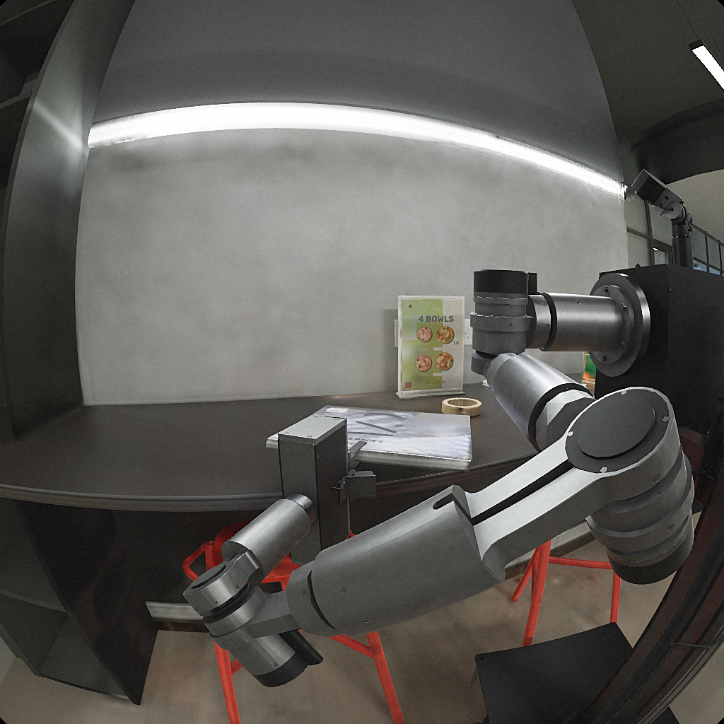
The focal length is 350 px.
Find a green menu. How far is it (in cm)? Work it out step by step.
Location: (425, 360)
Endpoints: (430, 295), (430, 397)
Apparent size = 397 − 295 = 102 px
True size ≈ 31.1 cm
Distance = focal length × true size ÷ apparent size = 350 × 31.1 ÷ 102 = 106.7 cm
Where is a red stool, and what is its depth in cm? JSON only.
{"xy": [387, 684], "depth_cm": 71.2}
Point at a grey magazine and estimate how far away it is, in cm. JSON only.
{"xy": [410, 438], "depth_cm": 52.6}
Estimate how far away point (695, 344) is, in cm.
33.6
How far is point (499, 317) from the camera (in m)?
0.405
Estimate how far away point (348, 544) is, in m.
0.173
